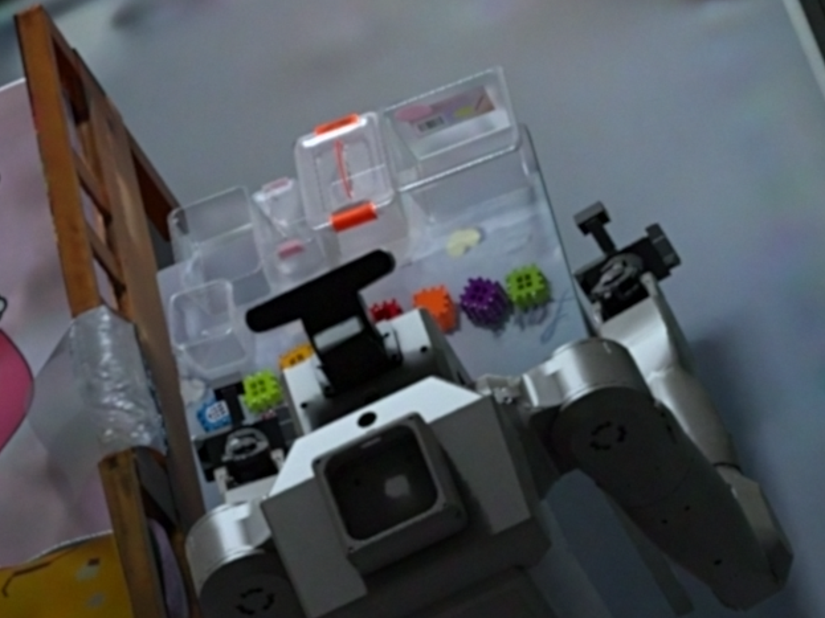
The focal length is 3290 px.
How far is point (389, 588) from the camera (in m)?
3.41
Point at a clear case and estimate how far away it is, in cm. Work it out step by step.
Location: (354, 204)
Edges: (302, 202), (389, 175)
Apparent size = √((389 - 302)² + (202 - 175)²) = 91 px
Real size ≈ 13.6 cm
Distance from the camera = focal length · real size / apparent size = 3290 · 13.6 / 91 = 491.7 cm
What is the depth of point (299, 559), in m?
3.44
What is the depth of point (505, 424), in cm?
346.7
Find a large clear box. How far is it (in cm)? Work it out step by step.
Location: (425, 151)
Edges: (389, 171), (517, 123)
Apparent size = √((517 - 389)² + (171 - 123)²) = 137 px
Real size ≈ 20.1 cm
Distance from the camera = focal length · real size / apparent size = 3290 · 20.1 / 137 = 482.7 cm
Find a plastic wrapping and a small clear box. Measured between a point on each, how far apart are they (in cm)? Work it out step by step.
Plastic wrapping: at (82, 392), depth ≈ 475.0 cm
Small clear box: at (220, 336), depth ≈ 473.3 cm
Gap in the image plane ≈ 21.7 cm
Depth gap = 475.0 - 473.3 = 1.7 cm
Distance = √(gap in the image plane² + depth gap²) = √(21.7² + 1.7²) = 21.8 cm
